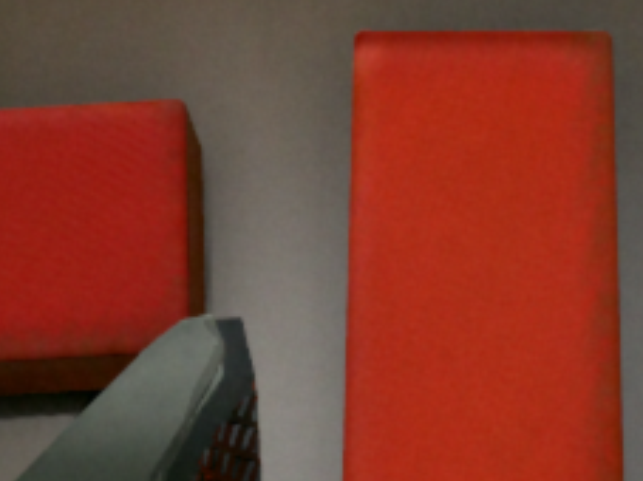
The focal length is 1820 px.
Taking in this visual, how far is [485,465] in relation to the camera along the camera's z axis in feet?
0.601

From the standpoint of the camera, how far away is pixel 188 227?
7.69 inches

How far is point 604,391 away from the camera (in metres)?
0.185

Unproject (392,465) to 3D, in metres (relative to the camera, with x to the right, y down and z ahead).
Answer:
(0.007, 0.023, 0.184)

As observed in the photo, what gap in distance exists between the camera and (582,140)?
0.194 m

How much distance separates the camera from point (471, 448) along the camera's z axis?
0.184 meters

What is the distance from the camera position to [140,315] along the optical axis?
0.628ft

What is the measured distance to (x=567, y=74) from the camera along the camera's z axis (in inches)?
7.75

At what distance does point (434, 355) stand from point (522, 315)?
1.0 cm

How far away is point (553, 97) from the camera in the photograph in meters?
0.196

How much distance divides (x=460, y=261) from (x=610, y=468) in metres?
0.027

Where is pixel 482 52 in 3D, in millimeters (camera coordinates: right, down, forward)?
(18, -21, 199)

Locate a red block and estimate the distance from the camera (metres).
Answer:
(499,199), 0.193 metres

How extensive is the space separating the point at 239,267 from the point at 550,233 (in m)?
0.038
